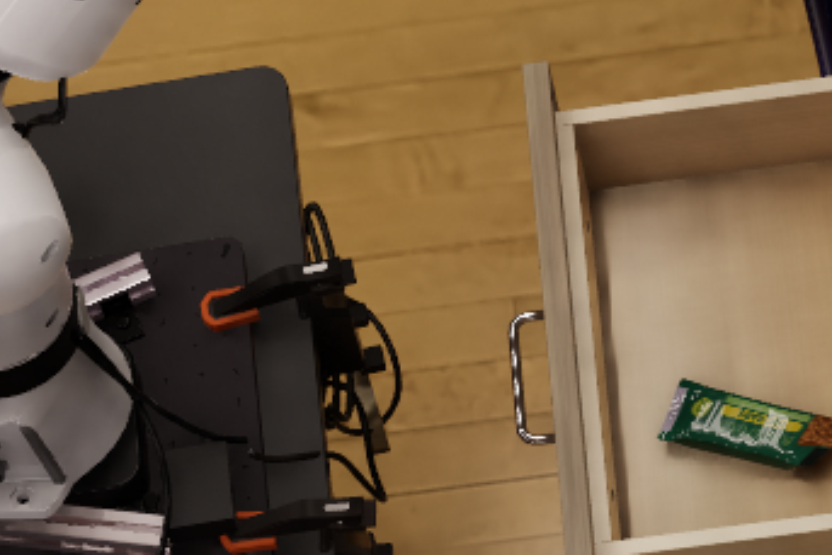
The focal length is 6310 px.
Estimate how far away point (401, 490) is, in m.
5.258
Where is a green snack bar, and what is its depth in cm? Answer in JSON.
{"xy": [762, 432], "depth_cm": 441.7}
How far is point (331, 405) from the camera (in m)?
4.519
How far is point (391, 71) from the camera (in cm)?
548.5
